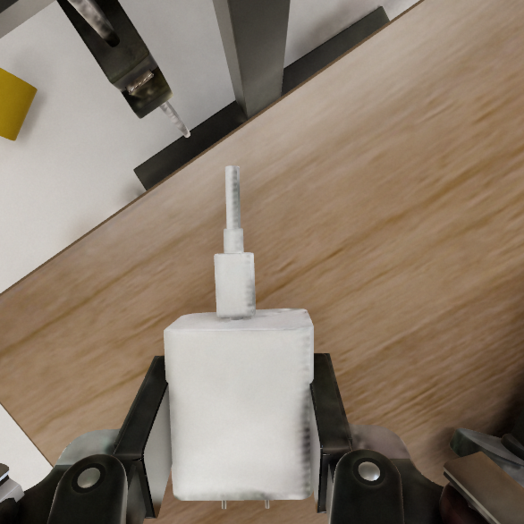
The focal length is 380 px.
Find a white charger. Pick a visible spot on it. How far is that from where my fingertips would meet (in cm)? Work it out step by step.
Where the fingertips would meet: pixel (243, 377), depth ~ 11.7 cm
White charger: pixel (228, 437), depth ~ 10.0 cm
Ahead = object depth - fingertip depth = 10.0 - 11.7 = -1.7 cm
Right of the fingertips ~ -0.3 cm
Down from the fingertips ~ 1.2 cm
Total distance = sqrt(ahead**2 + right**2 + down**2) = sqrt((-1.7)**2 + (-0.3)**2 + 1.2**2) = 2.1 cm
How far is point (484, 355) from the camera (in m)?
0.16
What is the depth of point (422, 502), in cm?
7.1
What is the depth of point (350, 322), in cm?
15.8
